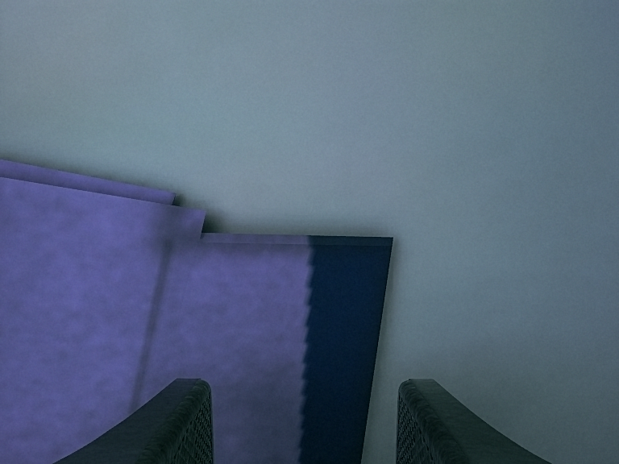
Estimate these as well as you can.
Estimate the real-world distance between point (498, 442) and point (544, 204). The estimated distance from point (544, 204) to point (498, 442) is 8 cm.
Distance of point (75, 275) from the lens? As far as I can tell, point (75, 275) is 13 cm from the camera.
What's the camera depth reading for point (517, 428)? The camera is separated from point (517, 428) by 18 cm.
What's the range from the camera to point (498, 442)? The depth of point (498, 442) is 9 cm.
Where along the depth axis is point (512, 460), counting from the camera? Point (512, 460) appears at a camera distance of 9 cm.
